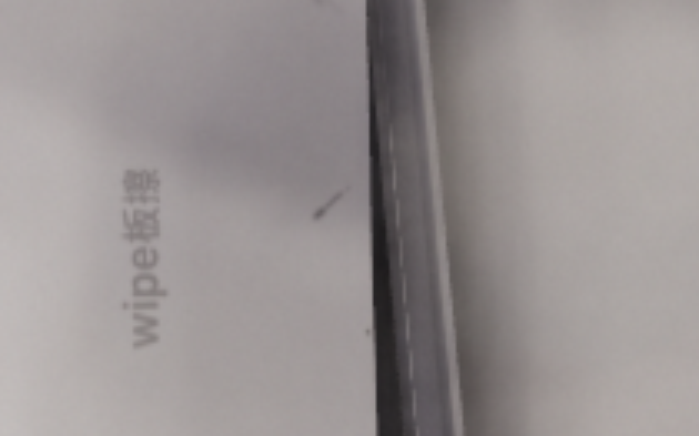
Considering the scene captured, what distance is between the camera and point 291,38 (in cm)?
14.3

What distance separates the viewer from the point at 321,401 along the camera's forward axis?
14.1 cm

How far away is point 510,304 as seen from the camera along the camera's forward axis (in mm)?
185

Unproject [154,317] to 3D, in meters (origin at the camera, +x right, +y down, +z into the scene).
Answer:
(-0.025, 0.013, 0.139)

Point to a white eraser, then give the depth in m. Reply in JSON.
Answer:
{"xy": [181, 211], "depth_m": 0.140}

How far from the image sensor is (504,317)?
7.29 inches

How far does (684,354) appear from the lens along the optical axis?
0.18 meters

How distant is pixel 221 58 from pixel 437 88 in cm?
5.5

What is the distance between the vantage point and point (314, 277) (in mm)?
141

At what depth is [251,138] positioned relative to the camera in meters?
0.14

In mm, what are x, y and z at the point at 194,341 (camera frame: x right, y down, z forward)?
(-20, 16, 139)

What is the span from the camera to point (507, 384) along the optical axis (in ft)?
0.61
